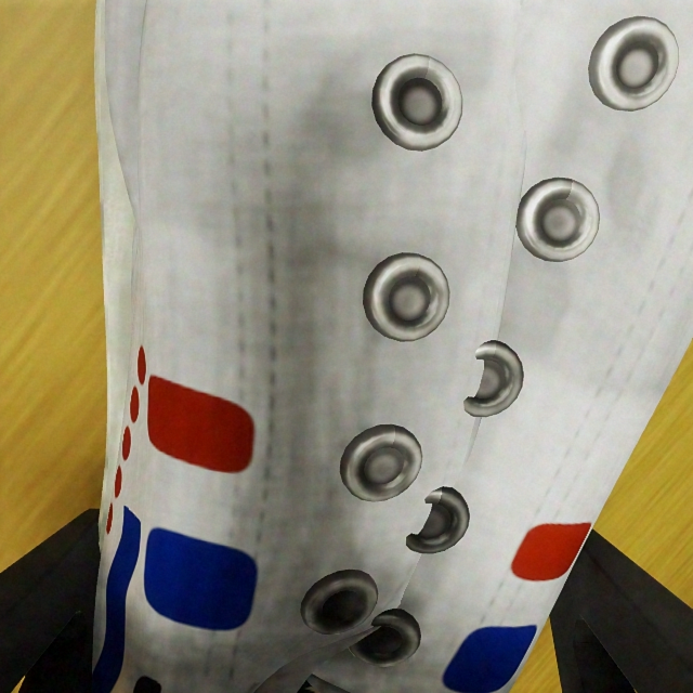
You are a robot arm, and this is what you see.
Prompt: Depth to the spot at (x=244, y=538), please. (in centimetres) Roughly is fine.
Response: I'd estimate 7 cm.

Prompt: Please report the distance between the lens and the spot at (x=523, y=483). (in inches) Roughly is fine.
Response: Its depth is about 3 in.

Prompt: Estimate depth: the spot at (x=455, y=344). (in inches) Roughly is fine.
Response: Estimated at 3 in.

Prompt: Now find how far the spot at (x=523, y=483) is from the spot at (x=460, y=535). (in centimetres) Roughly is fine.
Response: Roughly 1 cm.

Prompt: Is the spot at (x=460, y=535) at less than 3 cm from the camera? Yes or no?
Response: no

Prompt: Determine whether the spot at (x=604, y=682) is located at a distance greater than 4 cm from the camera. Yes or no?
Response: yes

